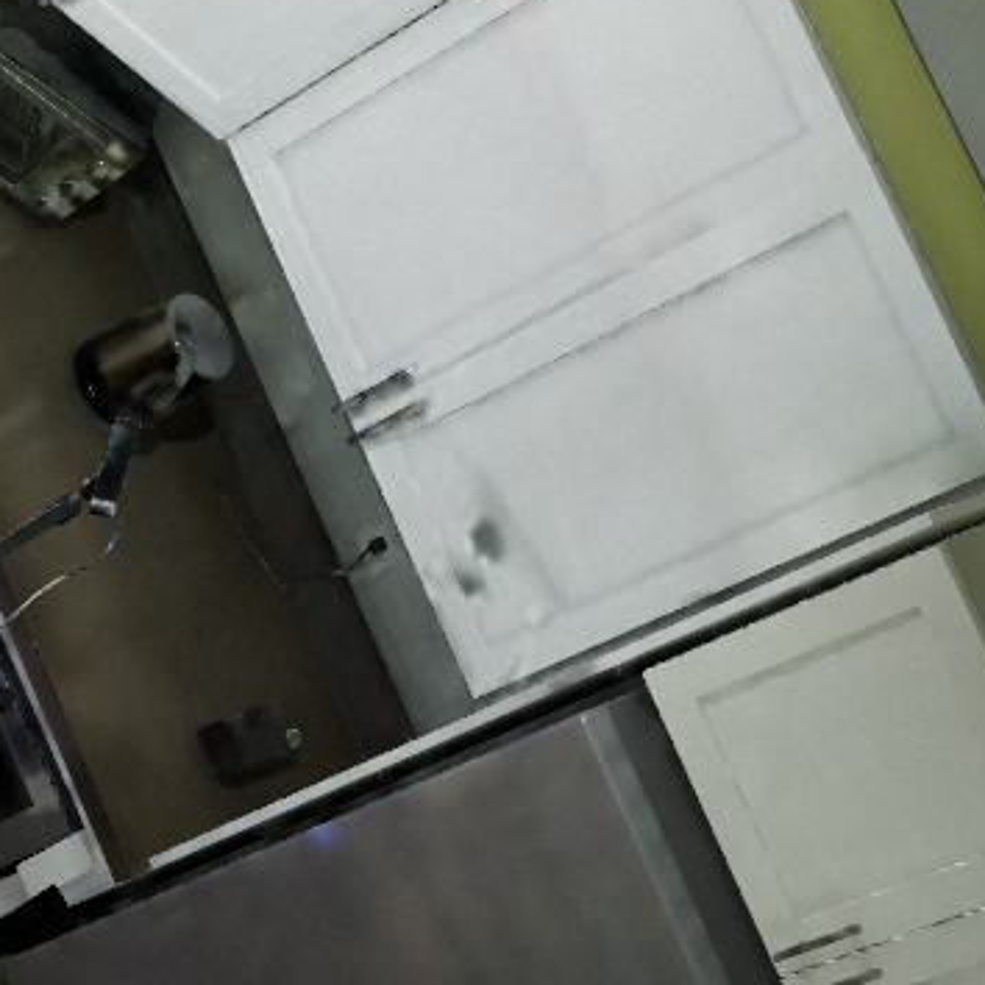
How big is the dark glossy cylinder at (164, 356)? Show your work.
Real span ≈ 22.7 cm
Endpoints: (94, 392), (224, 327)
Span in the image = √((224 - 94)² + (392 - 327)²) = 145 px
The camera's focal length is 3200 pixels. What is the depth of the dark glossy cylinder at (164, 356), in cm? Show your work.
Depth = focal length · real span / span in the image = 3200 · 22.7 / 145 = 501.0 cm
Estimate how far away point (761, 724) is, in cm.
406.7
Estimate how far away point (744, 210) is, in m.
4.301
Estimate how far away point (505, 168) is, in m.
4.532
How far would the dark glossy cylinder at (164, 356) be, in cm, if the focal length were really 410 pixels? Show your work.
Depth = focal length · real span / span in the image = 410 · 22.7 / 145 = 64.2 cm
